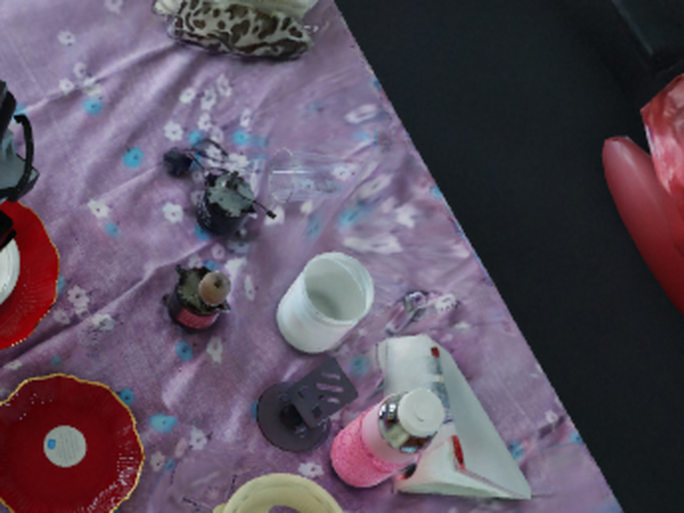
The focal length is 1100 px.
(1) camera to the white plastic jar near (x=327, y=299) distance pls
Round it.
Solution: The distance between the lens and the white plastic jar near (x=327, y=299) is 1.4 metres.
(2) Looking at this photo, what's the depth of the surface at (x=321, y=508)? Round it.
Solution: The camera sees the surface at (x=321, y=508) at a depth of 1.2 metres.
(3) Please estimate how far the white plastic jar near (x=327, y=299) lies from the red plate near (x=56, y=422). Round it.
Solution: From the white plastic jar near (x=327, y=299) to the red plate near (x=56, y=422) it is 0.4 metres.
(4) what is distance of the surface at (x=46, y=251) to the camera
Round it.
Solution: The range from the camera to the surface at (x=46, y=251) is 1.2 metres.
